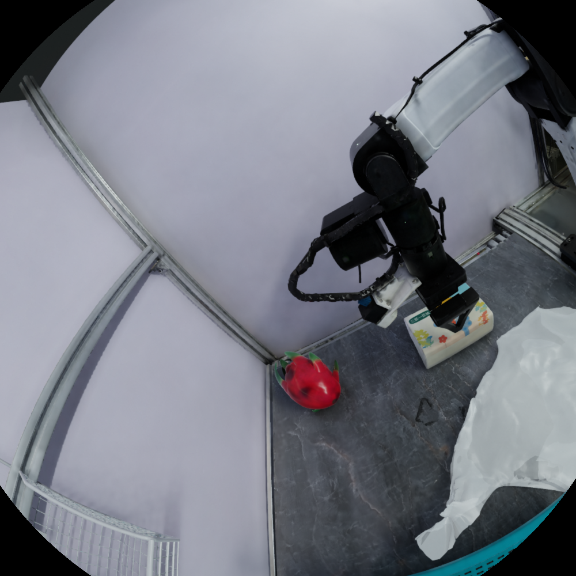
What distance separates the spot at (462, 397) from the camera?
27.3cm

What distance separates the red dragon fruit near (306, 382) from the camera?
38.5cm

What distance separates the spot at (286, 356) from the camera?
59.7cm

What distance separates the spot at (411, 127) from the camera?
15.6cm

What distance separates the spot at (337, 465) from the camera?
31.5cm

What distance separates the spot at (387, 415) from the camera?
33.4cm

I need the depth offset of the spot at (386, 367) relative to the spot at (454, 392), please.
11.4cm

Can you estimate how far the red dragon fruit near (306, 382) is from the spot at (462, 397)?
26.4cm

